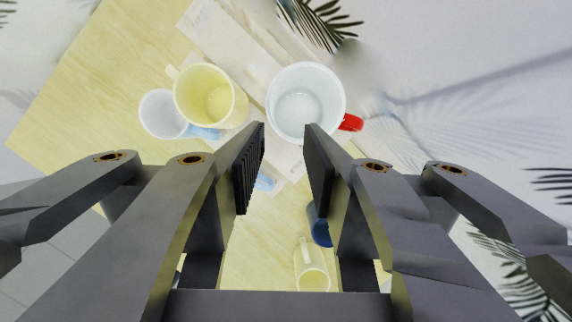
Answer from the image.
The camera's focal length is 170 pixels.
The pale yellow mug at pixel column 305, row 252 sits four hundred three millimetres from the camera.
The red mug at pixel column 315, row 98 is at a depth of two hundred fifty-two millimetres.
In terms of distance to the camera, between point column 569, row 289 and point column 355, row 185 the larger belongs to point column 355, row 185.
